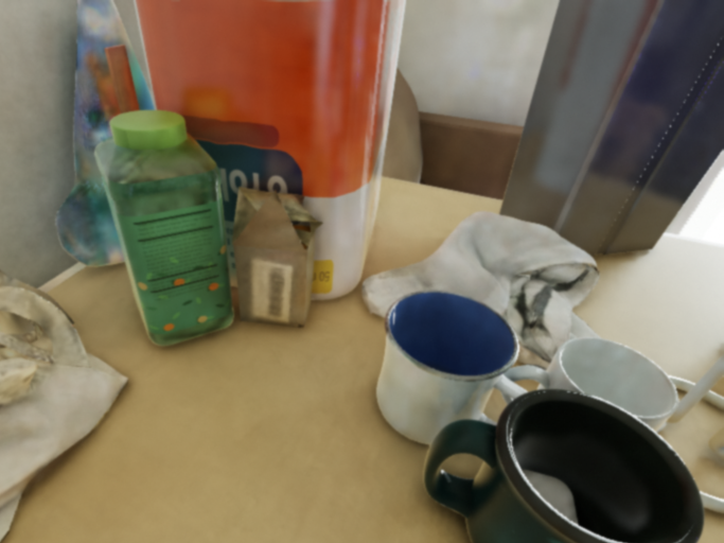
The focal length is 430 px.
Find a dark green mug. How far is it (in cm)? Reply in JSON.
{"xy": [524, 533], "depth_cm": 23.5}
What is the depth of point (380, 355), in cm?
42.1
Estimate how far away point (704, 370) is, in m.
0.43
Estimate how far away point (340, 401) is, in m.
0.38
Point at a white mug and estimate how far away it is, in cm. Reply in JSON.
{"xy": [458, 380], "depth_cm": 28.7}
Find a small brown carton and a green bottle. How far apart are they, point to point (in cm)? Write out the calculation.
Small brown carton: at (281, 274), depth ≈ 40.6 cm
Green bottle: at (141, 191), depth ≈ 31.8 cm
Gap in the image plane ≈ 11.0 cm
Depth gap = 40.6 - 31.8 = 8.8 cm
Straight-line distance = √(gap in the image plane² + depth gap²) = √(11.0² + 8.8²) = 14.1 cm
